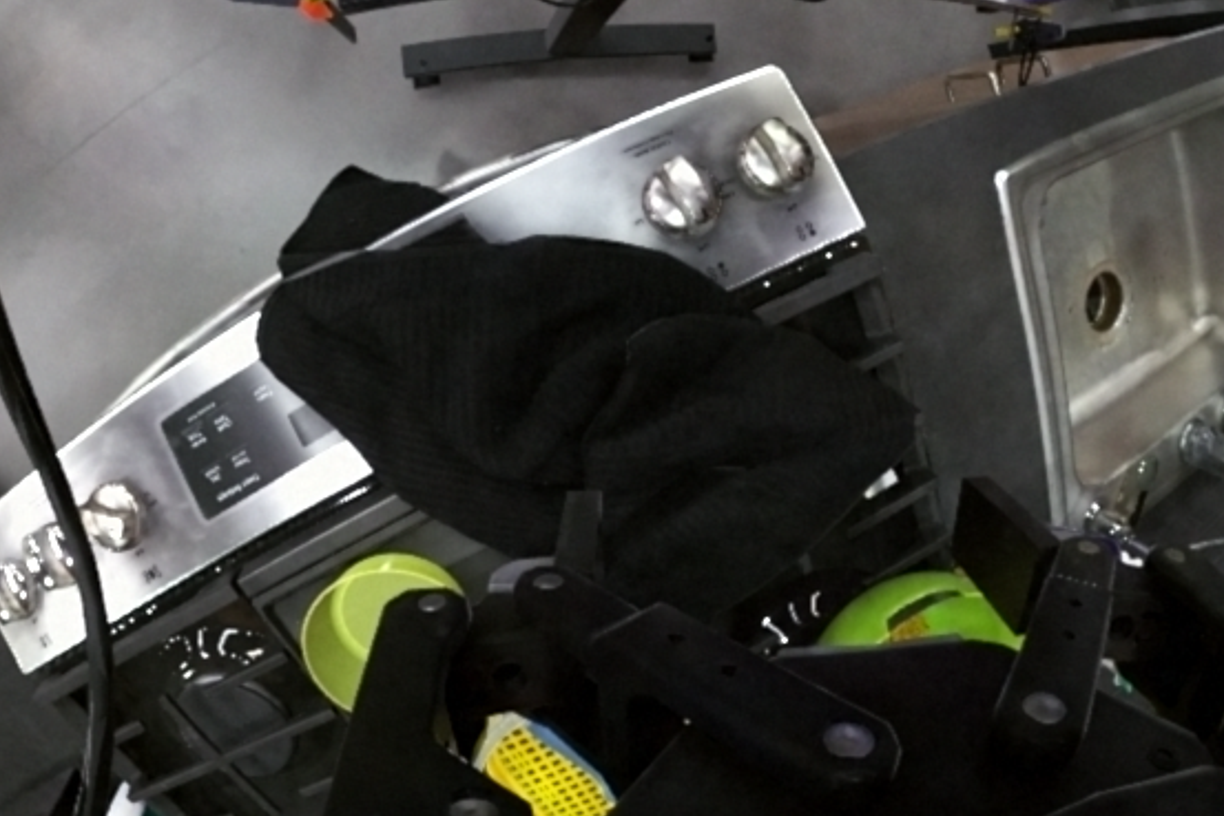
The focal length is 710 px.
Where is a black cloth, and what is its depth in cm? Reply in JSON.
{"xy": [563, 370], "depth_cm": 40.2}
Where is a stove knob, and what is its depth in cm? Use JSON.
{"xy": [127, 509], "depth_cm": 41.1}
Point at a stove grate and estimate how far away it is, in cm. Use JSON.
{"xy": [875, 346], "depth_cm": 46.9}
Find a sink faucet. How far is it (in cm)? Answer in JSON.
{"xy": [1222, 463], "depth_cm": 64.7}
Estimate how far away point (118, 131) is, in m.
1.04
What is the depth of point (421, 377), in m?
0.39
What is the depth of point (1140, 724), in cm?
7.1
